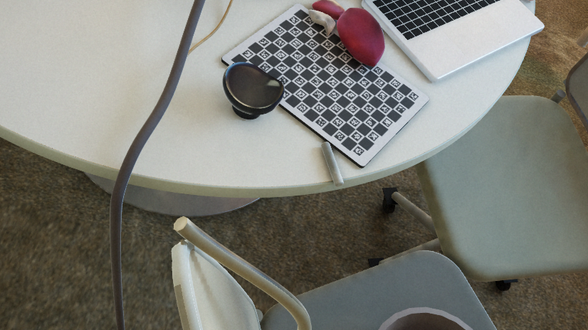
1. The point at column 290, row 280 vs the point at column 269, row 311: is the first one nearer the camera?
no
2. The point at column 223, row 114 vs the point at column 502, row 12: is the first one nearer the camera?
yes
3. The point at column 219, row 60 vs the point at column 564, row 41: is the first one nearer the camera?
yes
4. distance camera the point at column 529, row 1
about 1.33 meters
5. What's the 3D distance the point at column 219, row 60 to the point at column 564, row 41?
about 1.87 meters
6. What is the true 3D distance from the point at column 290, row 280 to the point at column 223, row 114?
about 0.78 meters
